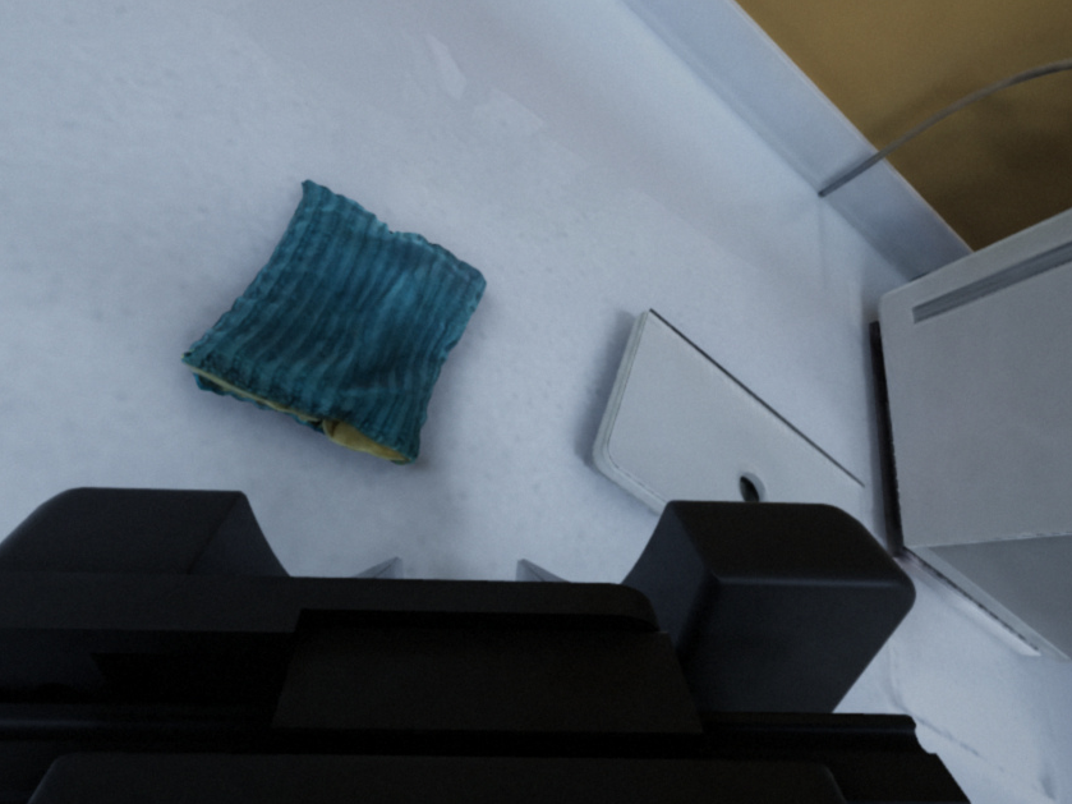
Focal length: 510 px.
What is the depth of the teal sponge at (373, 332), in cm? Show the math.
True size ≈ 7.7 cm
Opposite edges: (250, 282), (445, 361)
Apparent size = √((445 - 250)² + (361 - 282)²) = 210 px
Depth = focal length · true size / apparent size = 510 · 7.7 / 210 = 18.7 cm
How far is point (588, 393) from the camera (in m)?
0.26
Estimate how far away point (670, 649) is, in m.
0.04
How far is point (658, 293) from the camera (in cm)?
32.0
